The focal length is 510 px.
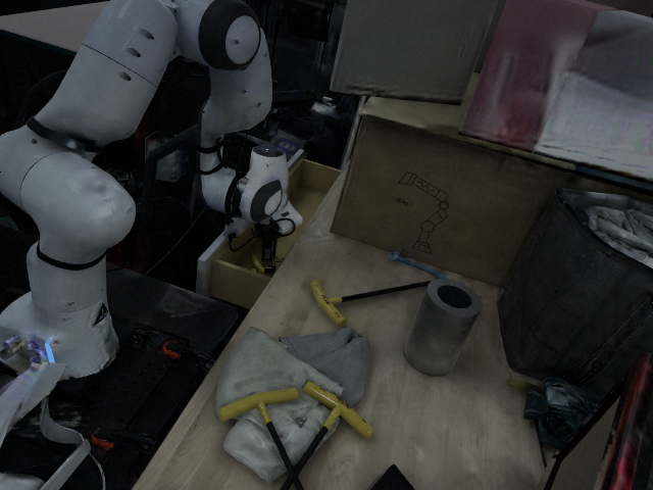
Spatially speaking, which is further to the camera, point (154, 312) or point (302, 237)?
point (302, 237)

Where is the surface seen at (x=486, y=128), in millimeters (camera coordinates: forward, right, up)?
(1056, 333, 244)

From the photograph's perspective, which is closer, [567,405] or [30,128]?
[30,128]

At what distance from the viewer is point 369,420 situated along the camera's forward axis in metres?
0.831

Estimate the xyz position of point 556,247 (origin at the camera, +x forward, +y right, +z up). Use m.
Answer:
(0.948, 0.431, -0.005)

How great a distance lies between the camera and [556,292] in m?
0.921

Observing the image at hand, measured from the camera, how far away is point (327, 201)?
4.647ft

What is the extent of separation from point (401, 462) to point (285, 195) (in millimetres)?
633

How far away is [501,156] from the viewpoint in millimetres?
1066

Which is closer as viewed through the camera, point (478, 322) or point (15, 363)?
point (15, 363)

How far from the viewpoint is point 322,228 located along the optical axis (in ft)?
4.250

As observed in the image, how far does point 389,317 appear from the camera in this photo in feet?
3.460

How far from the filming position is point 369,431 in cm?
78.9

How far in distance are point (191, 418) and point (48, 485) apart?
201 mm

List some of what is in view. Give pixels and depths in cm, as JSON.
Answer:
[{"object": "grey hollow cylinder", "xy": [442, 322], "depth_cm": 87.3}, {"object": "grey cloth", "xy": [334, 352], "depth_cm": 85.6}]

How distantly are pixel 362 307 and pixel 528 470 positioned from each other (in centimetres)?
42.1

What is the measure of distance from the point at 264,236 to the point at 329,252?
15.8 cm

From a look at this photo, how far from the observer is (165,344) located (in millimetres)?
991
